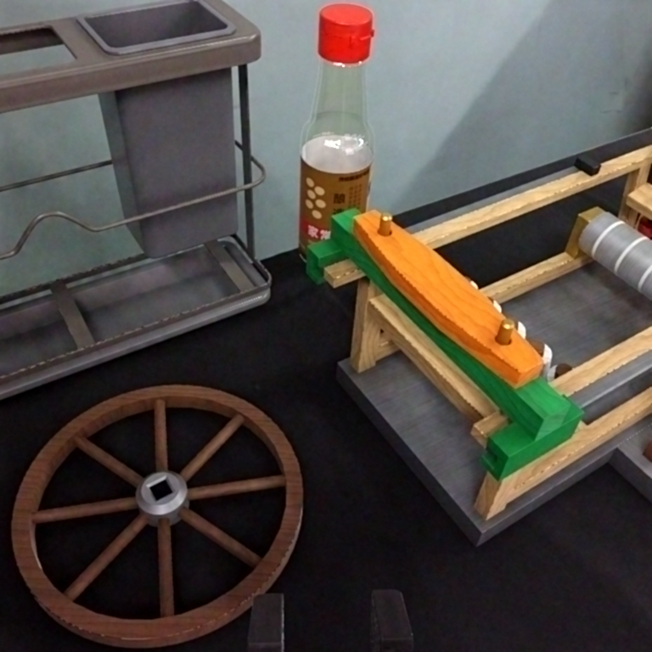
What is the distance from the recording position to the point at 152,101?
12.58 inches

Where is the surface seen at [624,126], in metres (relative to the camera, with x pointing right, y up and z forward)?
(0.529, 0.354, 1.190)

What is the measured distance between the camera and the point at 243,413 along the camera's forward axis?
0.360 meters

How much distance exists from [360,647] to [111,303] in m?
0.259

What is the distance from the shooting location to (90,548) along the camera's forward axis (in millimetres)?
317

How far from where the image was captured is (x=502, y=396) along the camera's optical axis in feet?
0.833

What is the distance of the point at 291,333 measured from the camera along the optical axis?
424 mm

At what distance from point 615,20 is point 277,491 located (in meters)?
0.956

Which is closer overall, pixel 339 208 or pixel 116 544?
pixel 116 544

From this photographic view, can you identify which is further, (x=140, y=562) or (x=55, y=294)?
(x=55, y=294)

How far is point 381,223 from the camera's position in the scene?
11.49 inches

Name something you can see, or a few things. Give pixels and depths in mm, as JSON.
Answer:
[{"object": "green wooden beam", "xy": [545, 412], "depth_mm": 240}, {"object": "orange wooden bar", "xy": [423, 272], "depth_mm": 278}, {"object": "sauce bottle", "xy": [340, 106], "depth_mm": 387}, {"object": "grey utensil holder", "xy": [96, 67], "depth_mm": 288}, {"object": "wheel", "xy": [162, 512], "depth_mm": 314}]

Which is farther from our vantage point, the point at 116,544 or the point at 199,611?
the point at 116,544

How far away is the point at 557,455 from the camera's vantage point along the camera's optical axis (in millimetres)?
329

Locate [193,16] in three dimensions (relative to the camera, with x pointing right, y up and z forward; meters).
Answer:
(-0.068, 0.160, 0.348)

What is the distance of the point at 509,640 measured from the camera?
0.296 meters

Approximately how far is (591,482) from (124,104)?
0.303m

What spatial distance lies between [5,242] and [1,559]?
17.62 inches
